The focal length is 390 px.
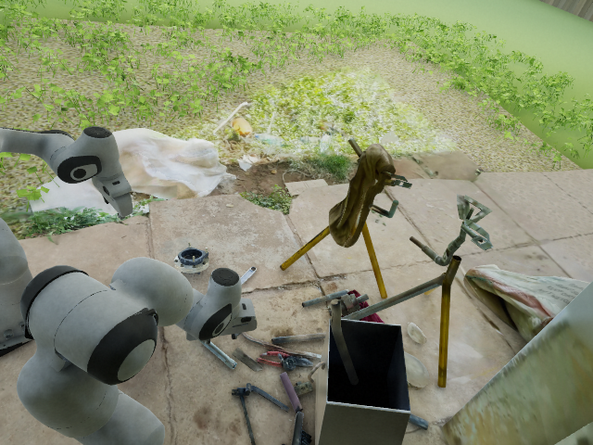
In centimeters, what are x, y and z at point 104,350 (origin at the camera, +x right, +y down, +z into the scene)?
(-25.8, 17.2, 53.1)

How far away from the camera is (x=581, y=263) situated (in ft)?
6.533

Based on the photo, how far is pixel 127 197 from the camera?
3.886 ft

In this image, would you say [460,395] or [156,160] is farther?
[156,160]

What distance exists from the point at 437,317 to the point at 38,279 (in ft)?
4.619

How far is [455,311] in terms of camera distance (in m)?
1.619

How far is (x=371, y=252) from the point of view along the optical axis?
60.38 inches

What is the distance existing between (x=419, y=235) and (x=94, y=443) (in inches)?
62.80

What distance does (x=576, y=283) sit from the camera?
1600 millimetres

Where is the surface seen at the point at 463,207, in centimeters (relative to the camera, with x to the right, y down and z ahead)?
(51.1, -4.7, 120.6)

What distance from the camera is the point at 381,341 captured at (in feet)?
3.620

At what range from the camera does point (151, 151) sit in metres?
2.032

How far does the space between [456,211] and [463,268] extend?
433 millimetres

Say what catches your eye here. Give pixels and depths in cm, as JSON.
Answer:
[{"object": "metal pipe stand", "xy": [446, 260], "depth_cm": 128.1}, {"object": "tube spanner", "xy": [228, 362], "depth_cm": 127.3}, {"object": "brown cover", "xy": [370, 164], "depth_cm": 127.8}, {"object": "long bent rod", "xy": [341, 341], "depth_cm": 106.9}]

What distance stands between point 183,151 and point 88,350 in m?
1.805

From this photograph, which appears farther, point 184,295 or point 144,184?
point 144,184

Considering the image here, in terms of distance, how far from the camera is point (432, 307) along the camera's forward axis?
1617mm
